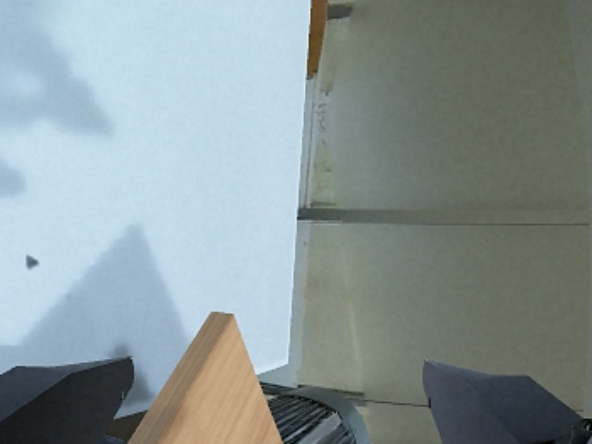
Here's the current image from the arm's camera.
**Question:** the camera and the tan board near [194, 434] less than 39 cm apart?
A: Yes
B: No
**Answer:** A

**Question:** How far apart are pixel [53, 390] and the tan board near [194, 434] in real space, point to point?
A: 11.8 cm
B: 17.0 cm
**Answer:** A

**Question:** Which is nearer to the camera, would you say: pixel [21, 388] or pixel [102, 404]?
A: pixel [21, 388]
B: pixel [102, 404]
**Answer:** A

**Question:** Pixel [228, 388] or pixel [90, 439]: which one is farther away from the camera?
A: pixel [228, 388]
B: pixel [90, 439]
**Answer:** A

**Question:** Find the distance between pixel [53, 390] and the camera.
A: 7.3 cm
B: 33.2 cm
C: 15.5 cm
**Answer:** A

